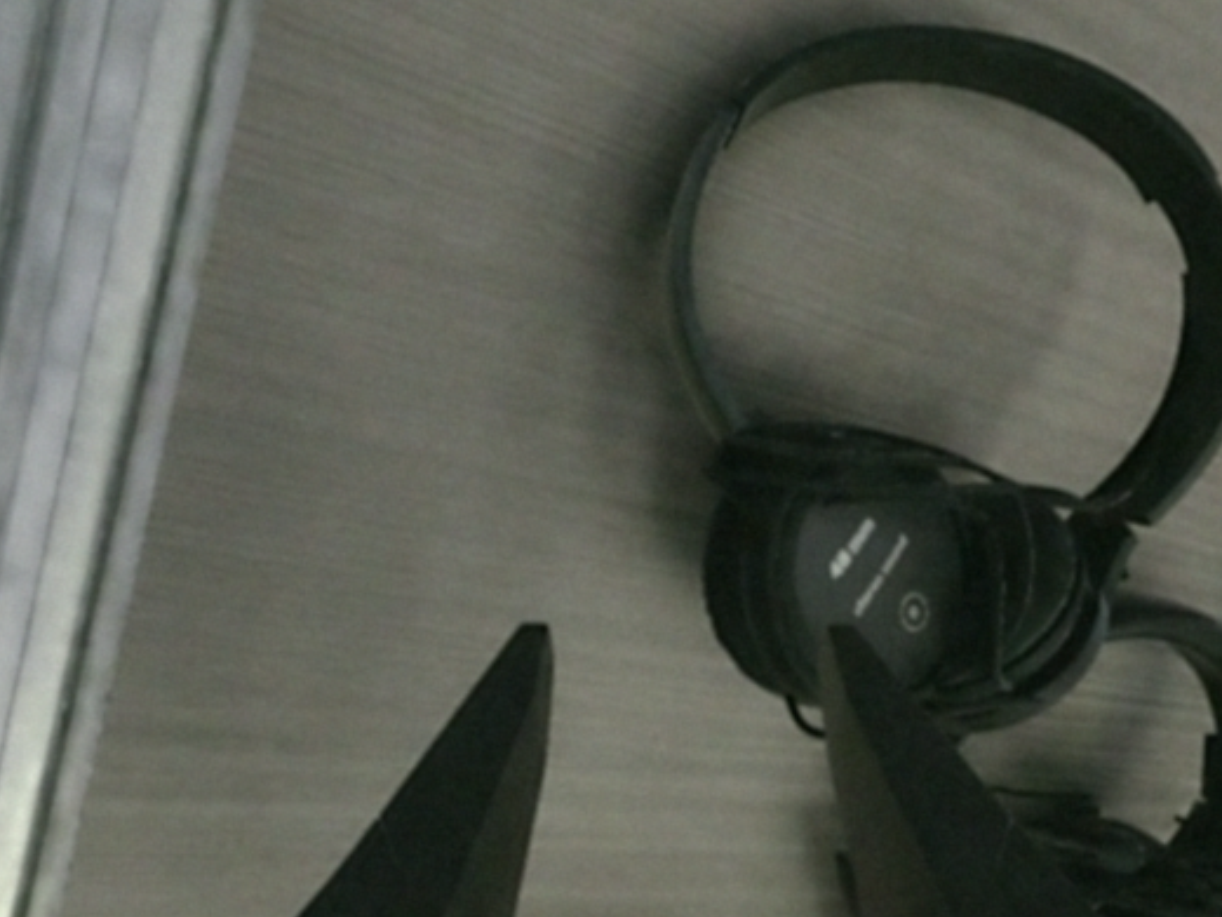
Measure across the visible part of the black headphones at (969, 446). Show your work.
Real size ≈ 17.9 cm
Edge pixels: (951, 26), (982, 733)
Apparent size = √((982 − 951)² + (733 − 26)²) = 708 px
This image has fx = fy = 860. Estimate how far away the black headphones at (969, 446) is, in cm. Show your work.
Depth = focal length × real size ÷ apparent size = 860 × 17.9 ÷ 708 = 21.7 cm
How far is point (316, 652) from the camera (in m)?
0.215
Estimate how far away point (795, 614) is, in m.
0.193
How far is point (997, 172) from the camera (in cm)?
26.1
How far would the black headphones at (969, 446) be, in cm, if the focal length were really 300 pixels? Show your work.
Depth = focal length × real size ÷ apparent size = 300 × 17.9 ÷ 708 = 7.6 cm
